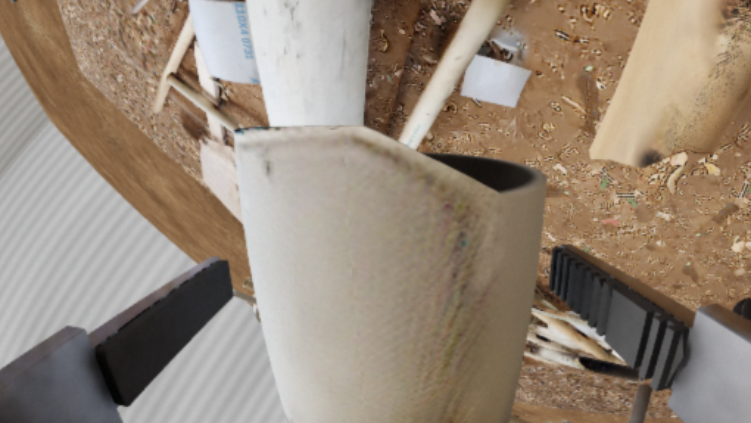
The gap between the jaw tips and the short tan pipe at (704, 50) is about 21.3 centimeters.
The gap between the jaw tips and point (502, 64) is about 28.1 centimeters.
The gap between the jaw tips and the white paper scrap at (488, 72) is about 29.0 centimeters.
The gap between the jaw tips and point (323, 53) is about 25.4 centimeters.
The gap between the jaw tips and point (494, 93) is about 29.9 centimeters.
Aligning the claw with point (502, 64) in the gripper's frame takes 10.3 centimeters right and 11.7 centimeters up.
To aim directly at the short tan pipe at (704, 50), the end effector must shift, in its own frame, up.
